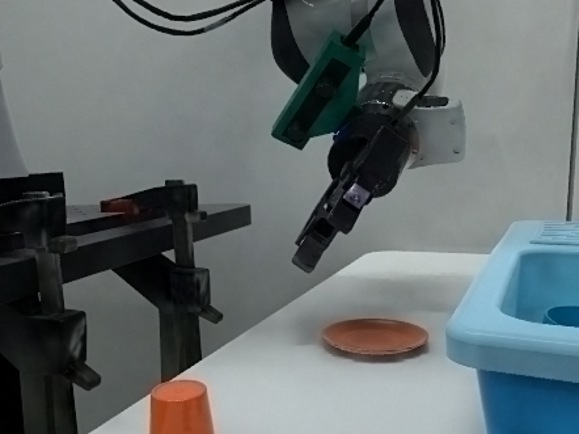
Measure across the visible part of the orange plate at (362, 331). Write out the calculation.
Actual size ≈ 9.7 cm
Edge pixels: (321, 336), (428, 336)
Size in the image = 428 − 321 = 107 px
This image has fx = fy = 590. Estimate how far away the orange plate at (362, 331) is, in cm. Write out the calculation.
Depth = focal length × actual size ÷ size in the image = 590 × 9.7 ÷ 107 = 53.5 cm
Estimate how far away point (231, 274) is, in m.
1.203
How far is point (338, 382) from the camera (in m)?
0.466
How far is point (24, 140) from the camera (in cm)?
135.2
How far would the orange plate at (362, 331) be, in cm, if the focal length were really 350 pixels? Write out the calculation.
Depth = focal length × actual size ÷ size in the image = 350 × 9.7 ÷ 107 = 31.7 cm
